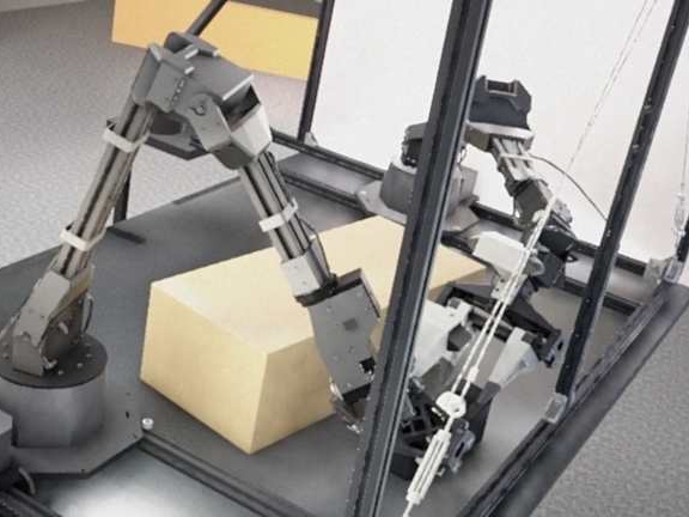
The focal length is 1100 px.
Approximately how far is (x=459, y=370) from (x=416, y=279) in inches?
29.45

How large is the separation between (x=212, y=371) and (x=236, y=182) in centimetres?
76.8

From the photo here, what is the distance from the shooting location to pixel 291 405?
1.229 metres

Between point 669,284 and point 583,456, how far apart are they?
101.5cm

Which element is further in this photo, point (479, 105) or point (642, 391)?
point (642, 391)

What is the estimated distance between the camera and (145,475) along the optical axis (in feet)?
3.731

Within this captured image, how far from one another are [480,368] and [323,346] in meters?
0.506

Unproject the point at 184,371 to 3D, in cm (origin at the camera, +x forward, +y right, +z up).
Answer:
(124.5, -18.1, -12.8)

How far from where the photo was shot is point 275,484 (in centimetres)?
116.7

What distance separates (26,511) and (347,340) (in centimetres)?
34.1

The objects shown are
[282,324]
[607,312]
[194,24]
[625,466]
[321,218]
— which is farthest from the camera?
[625,466]

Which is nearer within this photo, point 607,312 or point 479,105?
point 479,105

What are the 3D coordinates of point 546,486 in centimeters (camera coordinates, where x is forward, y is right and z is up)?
(125.9, 22.9, -25.9)

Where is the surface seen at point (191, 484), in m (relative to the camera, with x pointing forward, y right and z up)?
(1.139, -0.159, -0.234)

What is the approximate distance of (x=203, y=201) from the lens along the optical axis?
6.004ft

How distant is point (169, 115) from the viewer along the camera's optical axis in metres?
1.019

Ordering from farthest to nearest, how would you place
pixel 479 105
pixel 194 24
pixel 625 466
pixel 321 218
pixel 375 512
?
pixel 625 466 → pixel 194 24 → pixel 321 218 → pixel 479 105 → pixel 375 512

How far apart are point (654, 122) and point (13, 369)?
28.63 inches

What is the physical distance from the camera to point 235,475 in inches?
44.65

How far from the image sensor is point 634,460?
276.2 centimetres

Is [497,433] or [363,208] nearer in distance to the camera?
[497,433]

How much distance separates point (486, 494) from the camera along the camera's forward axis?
1198 mm

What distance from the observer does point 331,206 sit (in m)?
1.915
